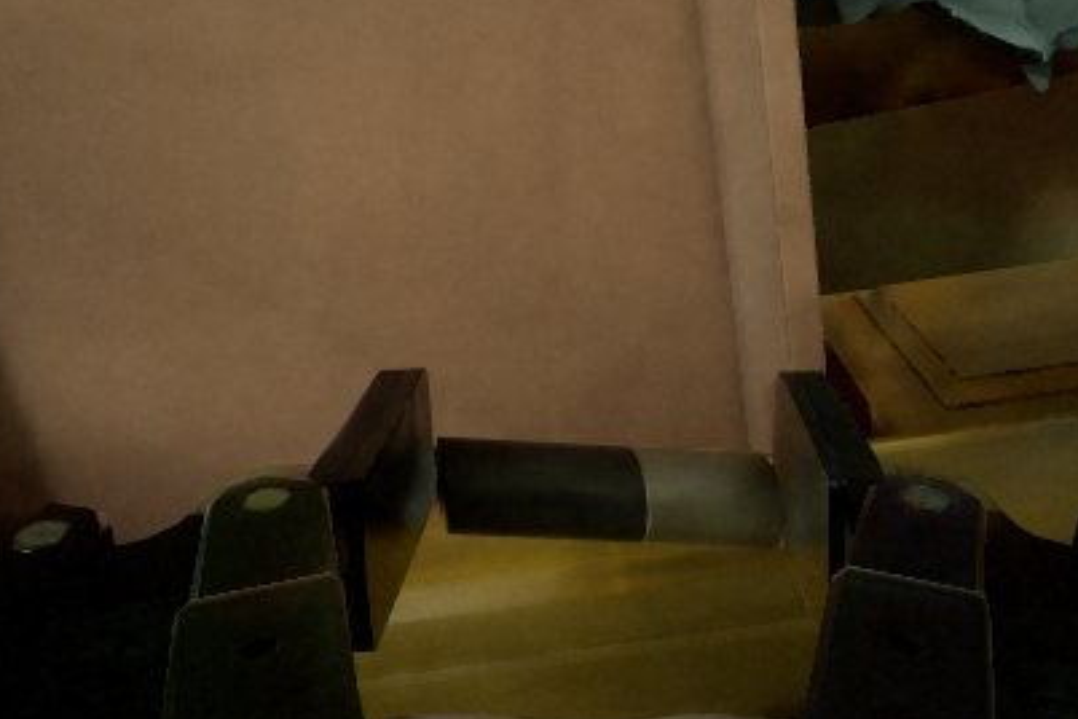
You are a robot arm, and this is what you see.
The true length of the large battery, not its pixel size, is 1.9 in.
Edge to edge, the large battery spans 0.5 in.
The distance between the camera and the large battery comes out to 5.1 in.
